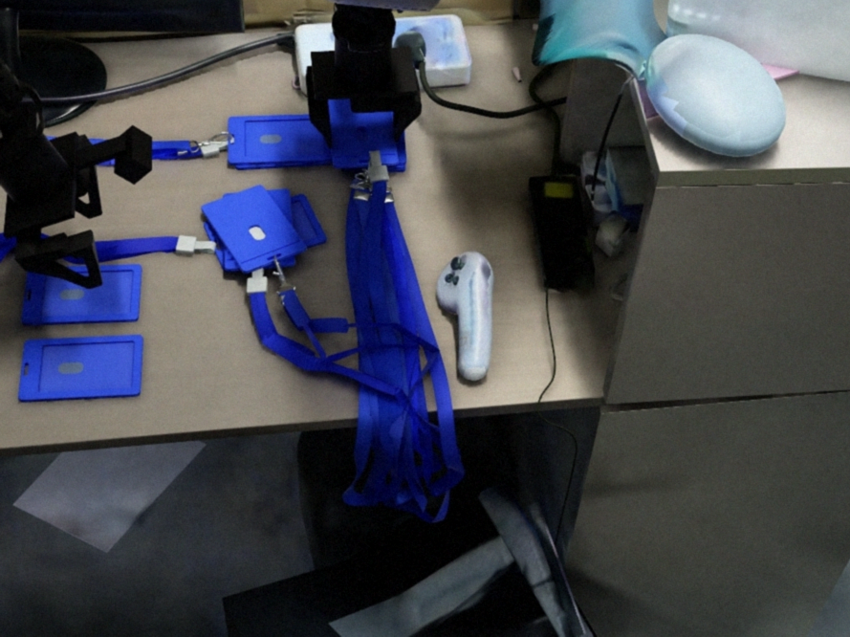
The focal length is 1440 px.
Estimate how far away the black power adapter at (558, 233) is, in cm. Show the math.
True size ~ 5.3 cm
Endpoints: (535, 238), (586, 229)
Apparent size = sqrt((586 - 535)**2 + (238 - 229)**2) = 52 px
Depth = focal length * true size / apparent size = 1440 * 5.3 / 52 = 146.8 cm
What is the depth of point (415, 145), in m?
1.563
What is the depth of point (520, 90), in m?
1.628
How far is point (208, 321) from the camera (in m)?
1.397
